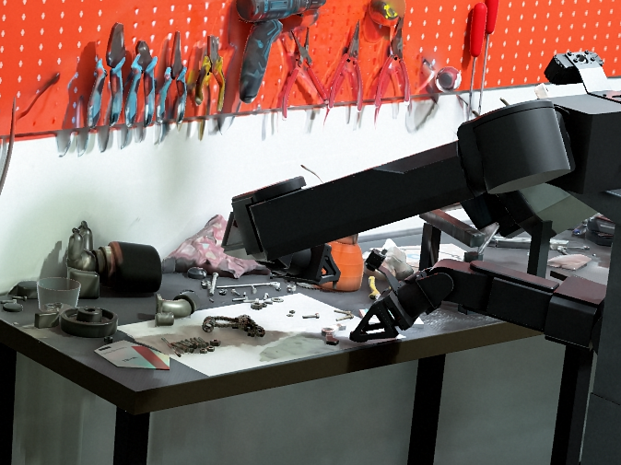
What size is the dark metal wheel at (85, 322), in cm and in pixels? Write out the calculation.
Actual size ≈ 9.5 cm
Edge pixels: (60, 322), (117, 322)
Size in pixels = 117 - 60 = 57 px
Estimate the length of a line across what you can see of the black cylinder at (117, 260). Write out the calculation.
Actual size ≈ 16.5 cm
Edge pixels: (66, 260), (161, 260)
Size in pixels = 161 - 66 = 95 px
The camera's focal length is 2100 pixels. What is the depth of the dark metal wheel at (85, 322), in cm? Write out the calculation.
Distance = focal length * actual size / size in pixels = 2100 * 9.5 / 57 = 350.0 cm
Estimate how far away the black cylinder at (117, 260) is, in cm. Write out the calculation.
Distance = focal length * actual size / size in pixels = 2100 * 16.5 / 95 = 364.7 cm
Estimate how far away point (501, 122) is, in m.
2.905
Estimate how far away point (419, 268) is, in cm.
386.2
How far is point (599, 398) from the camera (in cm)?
308.0
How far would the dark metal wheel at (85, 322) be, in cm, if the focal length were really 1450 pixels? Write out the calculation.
Distance = focal length * actual size / size in pixels = 1450 * 9.5 / 57 = 241.7 cm
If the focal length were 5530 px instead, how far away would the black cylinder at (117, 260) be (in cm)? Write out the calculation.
Distance = focal length * actual size / size in pixels = 5530 * 16.5 / 95 = 960.5 cm
